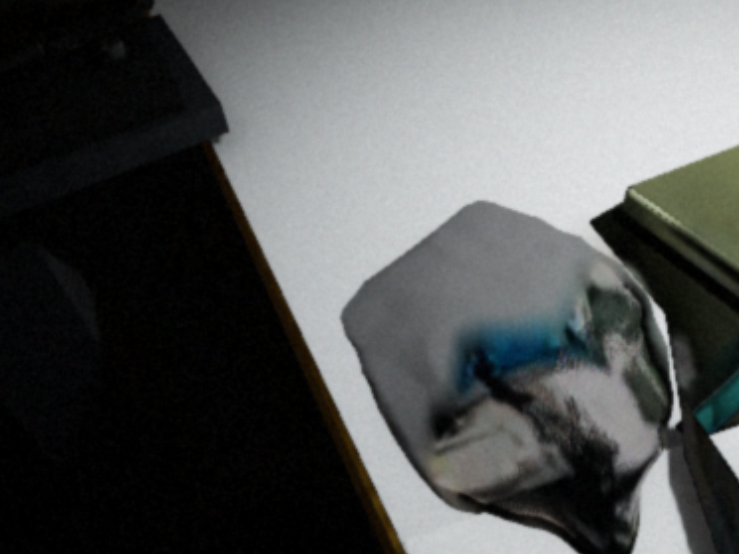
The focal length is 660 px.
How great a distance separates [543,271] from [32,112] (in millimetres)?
181

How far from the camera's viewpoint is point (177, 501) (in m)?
0.41

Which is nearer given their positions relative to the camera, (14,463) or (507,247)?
(507,247)

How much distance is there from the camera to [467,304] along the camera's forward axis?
17.3 centimetres

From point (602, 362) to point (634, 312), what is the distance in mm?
21

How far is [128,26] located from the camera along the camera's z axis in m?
0.27

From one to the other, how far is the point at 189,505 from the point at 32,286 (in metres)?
0.21

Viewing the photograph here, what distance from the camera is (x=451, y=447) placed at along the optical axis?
147 mm

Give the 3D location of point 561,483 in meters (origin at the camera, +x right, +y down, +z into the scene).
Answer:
(0.038, 0.042, 0.137)

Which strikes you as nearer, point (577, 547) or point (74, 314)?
point (577, 547)

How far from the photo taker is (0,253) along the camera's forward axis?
25.5cm

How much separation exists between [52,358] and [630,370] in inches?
9.91

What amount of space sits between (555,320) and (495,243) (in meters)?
0.03

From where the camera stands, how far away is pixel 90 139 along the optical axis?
22.6 centimetres

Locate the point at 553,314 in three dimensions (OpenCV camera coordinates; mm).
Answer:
(46, 9, 169)

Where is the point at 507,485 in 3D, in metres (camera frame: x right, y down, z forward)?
(0.028, 0.043, 0.140)

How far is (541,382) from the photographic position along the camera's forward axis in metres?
0.15

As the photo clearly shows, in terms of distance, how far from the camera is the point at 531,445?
142mm

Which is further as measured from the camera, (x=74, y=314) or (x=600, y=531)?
(x=74, y=314)

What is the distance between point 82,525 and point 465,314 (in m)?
0.82

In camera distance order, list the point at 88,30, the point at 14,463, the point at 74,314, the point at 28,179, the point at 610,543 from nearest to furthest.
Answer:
1. the point at 610,543
2. the point at 28,179
3. the point at 88,30
4. the point at 74,314
5. the point at 14,463

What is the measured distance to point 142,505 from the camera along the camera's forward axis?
400mm

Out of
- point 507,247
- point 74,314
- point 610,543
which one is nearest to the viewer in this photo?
point 610,543
